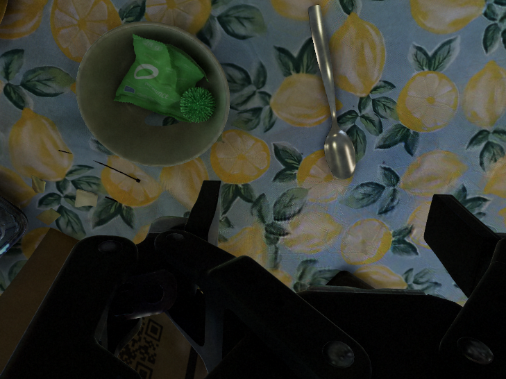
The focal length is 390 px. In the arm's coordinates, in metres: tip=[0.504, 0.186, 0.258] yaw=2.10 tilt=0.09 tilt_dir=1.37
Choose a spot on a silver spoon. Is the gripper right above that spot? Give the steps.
Silver spoon: pixel (336, 141)
Where the gripper would land: (266, 64)
Offset right in the image ~ 0.093 m
Offset up in the image ~ -0.090 m
Image right, in the arm's axes = (cos(yaw), sin(yaw)) = (cos(2.10), sin(2.10)) = (-0.505, 0.863)
Image up, in the arm's axes = (-sin(yaw), cos(yaw)) = (-0.863, -0.505)
Move = offset right * image right + offset up * image up = 0.093 * (-0.505, 0.863) + (-0.090) * (-0.863, -0.505) = (0.031, 0.126) m
Goal = tip + move = (0.504, 0.186) + (0.031, 0.126) = (0.535, 0.312) m
Distance to move = sqrt(0.031**2 + 0.126**2) = 0.130 m
Lined up (within 0.02 m)? 0.130 >= 0.02, so no
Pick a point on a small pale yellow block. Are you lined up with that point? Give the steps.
Small pale yellow block: pixel (89, 197)
Where the gripper would land: (266, 64)
Offset right in the image ~ -0.209 m
Offset up in the image ~ -0.173 m
Image right, in the arm's axes = (cos(yaw), sin(yaw)) = (cos(2.10), sin(2.10)) = (-0.505, 0.863)
Image up, in the arm's axes = (-sin(yaw), cos(yaw)) = (-0.863, -0.505)
Move = offset right * image right + offset up * image up = -0.209 * (-0.505, 0.863) + (-0.173) * (-0.863, -0.505) = (0.255, -0.093) m
Goal = tip + move = (0.504, 0.186) + (0.255, -0.093) = (0.759, 0.093) m
Distance to move = sqrt(0.255**2 + (-0.093)**2) = 0.271 m
Lined up (within 0.02 m)? 0.271 >= 0.02, so no
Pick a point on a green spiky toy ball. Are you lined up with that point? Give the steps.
Green spiky toy ball: pixel (189, 103)
Where the gripper would land: (266, 64)
Offset right in the image ~ -0.083 m
Offset up in the image ~ -0.038 m
Image right, in the arm's axes = (cos(yaw), sin(yaw)) = (cos(2.10), sin(2.10)) = (-0.505, 0.863)
Image up, in the arm's axes = (-sin(yaw), cos(yaw)) = (-0.863, -0.505)
Move = offset right * image right + offset up * image up = -0.083 * (-0.505, 0.863) + (-0.038) * (-0.863, -0.505) = (0.075, -0.052) m
Goal = tip + move = (0.504, 0.186) + (0.075, -0.052) = (0.579, 0.134) m
Distance to move = sqrt(0.075**2 + (-0.052)**2) = 0.091 m
Lined up (within 0.02 m)? 0.091 >= 0.02, so no
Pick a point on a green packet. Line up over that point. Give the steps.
Green packet: pixel (160, 78)
Where the gripper would land: (266, 64)
Offset right in the image ~ -0.111 m
Offset up in the image ~ -0.012 m
Image right, in the arm's axes = (cos(yaw), sin(yaw)) = (cos(2.10), sin(2.10)) = (-0.505, 0.863)
Image up, in the arm's axes = (-sin(yaw), cos(yaw)) = (-0.863, -0.505)
Move = offset right * image right + offset up * image up = -0.111 * (-0.505, 0.863) + (-0.012) * (-0.863, -0.505) = (0.066, -0.090) m
Goal = tip + move = (0.504, 0.186) + (0.066, -0.090) = (0.570, 0.096) m
Distance to move = sqrt(0.066**2 + (-0.090)**2) = 0.112 m
Lined up before moving (within 0.02 m)? 0.112 >= 0.02, so no
